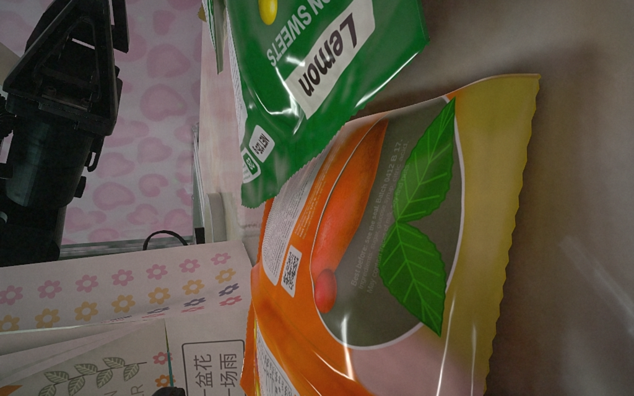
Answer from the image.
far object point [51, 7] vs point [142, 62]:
point [142, 62]
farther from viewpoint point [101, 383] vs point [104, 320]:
point [104, 320]
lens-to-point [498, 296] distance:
2.8 inches
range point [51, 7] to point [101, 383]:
11.5 inches
